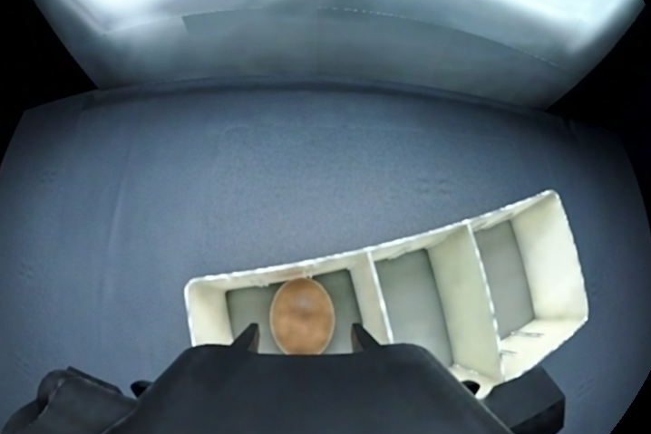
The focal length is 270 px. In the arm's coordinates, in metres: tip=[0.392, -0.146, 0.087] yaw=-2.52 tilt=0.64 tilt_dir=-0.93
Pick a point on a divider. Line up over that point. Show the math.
Divider: at (464, 275)
Spot straight below the gripper: (305, 328)
Gap right in the picture ≈ 0.108 m
Gap up in the picture ≈ 0.026 m
Picture right, in the arm's axes = (cos(yaw), sin(yaw)) = (cos(-2.52), sin(-2.52)) = (-0.813, -0.582)
Picture up, in the arm's axes = (-sin(yaw), cos(yaw)) = (0.582, -0.813)
Move = gap right × picture right + gap up × picture up = 0.108 × (-0.813, -0.582) + 0.026 × (0.582, -0.813) = (-0.073, -0.084) m
Target = tip + move = (0.392, -0.146) + (-0.073, -0.084) = (0.319, -0.230) m
Length of the move = √((-0.073)² + (-0.084)²) = 0.111 m
Lined up before moving (within 0.02 m)? 0.111 ≥ 0.02, so no
